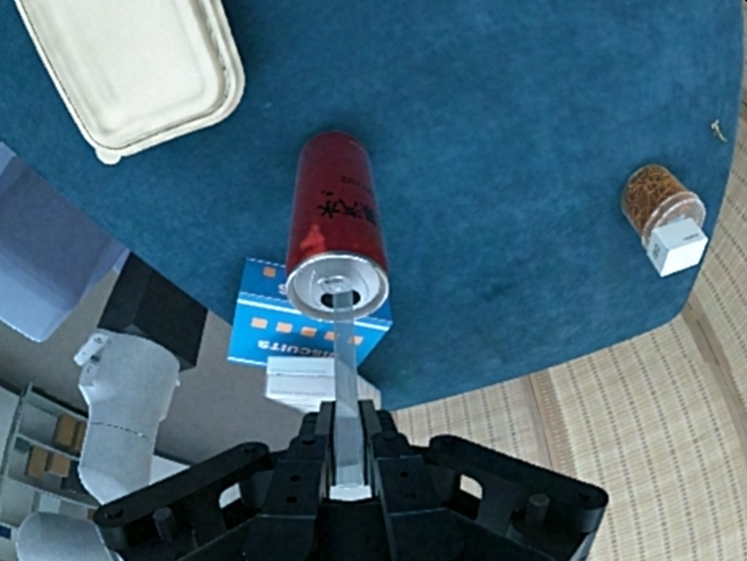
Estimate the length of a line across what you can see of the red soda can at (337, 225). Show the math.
Actual size ≈ 5.2 cm
Endpoints: (289, 228), (381, 223)
Size in the image = √((381 − 289)² + (228 − 223)²) = 92 px
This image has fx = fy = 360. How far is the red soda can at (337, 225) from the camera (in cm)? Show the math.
Distance from the camera = focal length × actual size ÷ size in the image = 360 × 5.2 ÷ 92 = 20.3 cm
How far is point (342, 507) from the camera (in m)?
0.076
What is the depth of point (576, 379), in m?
0.808
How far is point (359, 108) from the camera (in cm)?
23.7
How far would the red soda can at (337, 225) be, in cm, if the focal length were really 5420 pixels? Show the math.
Distance from the camera = focal length × actual size ÷ size in the image = 5420 × 5.2 ÷ 92 = 306.3 cm
